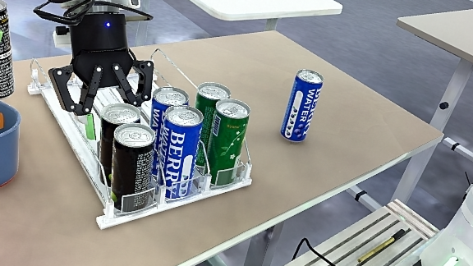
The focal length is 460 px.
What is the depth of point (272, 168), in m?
0.804
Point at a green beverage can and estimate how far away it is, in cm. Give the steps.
Location: (225, 142)
Opposite edges: (220, 169), (234, 99)
Span in the image = sqrt((234 - 220)^2 + (169 - 99)^2) = 71 px
Physical span: about 10.9 cm
Depth = focal length * physical span / span in the image = 460 * 10.9 / 71 = 70.6 cm
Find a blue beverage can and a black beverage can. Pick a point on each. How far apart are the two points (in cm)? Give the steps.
Blue beverage can: pixel (178, 129), depth: about 60.1 cm
Black beverage can: pixel (129, 162), depth: about 57.9 cm
Difference across the image: about 7.2 cm
Depth difference = 60.1 - 57.9 = 2.2 cm
Straight-line distance = sqrt(difference across the image^2 + depth difference^2) = sqrt(7.2^2 + 2.2^2) = 7.5 cm
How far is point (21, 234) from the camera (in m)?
0.577
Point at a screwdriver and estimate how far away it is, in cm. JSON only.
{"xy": [359, 259], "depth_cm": 84.6}
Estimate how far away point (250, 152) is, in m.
0.832
